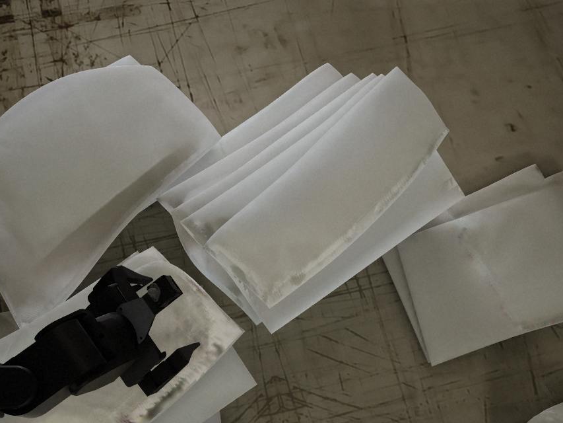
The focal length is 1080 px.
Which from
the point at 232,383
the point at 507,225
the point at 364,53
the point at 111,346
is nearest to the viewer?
the point at 111,346

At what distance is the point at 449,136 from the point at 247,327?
431mm

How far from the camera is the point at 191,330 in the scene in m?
1.300

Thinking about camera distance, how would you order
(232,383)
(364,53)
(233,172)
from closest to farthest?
(232,383), (233,172), (364,53)

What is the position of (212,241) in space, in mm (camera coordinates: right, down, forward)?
(-84, 36, 1313)

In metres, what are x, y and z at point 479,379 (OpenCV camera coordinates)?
(0.280, 0.238, 1.537)

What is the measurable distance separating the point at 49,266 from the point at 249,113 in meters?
0.410

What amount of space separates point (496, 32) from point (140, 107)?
23.56 inches

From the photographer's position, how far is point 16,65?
1628 millimetres

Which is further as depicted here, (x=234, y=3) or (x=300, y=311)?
(x=234, y=3)

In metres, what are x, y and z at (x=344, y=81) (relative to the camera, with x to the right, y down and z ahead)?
(0.090, -0.185, 1.550)

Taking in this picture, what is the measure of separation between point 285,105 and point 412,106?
0.231m

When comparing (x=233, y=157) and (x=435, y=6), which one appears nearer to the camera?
(x=233, y=157)

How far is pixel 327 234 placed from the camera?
4.340ft

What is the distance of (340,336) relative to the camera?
1538 mm

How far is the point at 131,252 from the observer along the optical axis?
155.0 centimetres

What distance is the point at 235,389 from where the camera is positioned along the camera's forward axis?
135.2 centimetres

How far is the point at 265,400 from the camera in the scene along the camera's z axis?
1.498 meters

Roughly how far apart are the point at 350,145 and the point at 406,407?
393 millimetres

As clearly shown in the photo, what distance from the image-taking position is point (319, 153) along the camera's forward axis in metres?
1.367

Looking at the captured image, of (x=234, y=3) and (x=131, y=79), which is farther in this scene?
(x=234, y=3)

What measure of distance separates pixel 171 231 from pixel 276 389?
0.273 metres

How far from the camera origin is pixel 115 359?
1.140m
